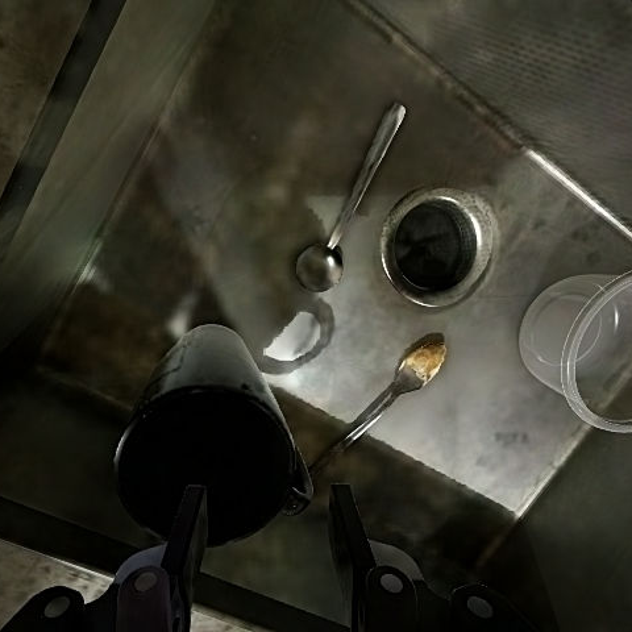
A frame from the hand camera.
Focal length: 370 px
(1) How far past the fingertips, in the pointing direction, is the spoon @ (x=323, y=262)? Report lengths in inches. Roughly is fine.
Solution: 8 inches
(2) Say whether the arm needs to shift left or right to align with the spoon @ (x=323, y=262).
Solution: right
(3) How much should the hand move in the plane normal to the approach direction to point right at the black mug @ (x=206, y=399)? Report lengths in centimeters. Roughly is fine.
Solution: 5 centimeters left, 3 centimeters down
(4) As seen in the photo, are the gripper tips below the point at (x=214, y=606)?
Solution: no
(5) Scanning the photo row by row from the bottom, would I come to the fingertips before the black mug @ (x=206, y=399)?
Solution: yes
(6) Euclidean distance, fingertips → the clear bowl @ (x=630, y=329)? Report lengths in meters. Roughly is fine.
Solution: 0.42 meters
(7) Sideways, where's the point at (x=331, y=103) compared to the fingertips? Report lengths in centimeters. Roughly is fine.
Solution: 5 centimeters right
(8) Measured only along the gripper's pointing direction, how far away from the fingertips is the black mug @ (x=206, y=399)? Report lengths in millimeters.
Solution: 172 millimeters
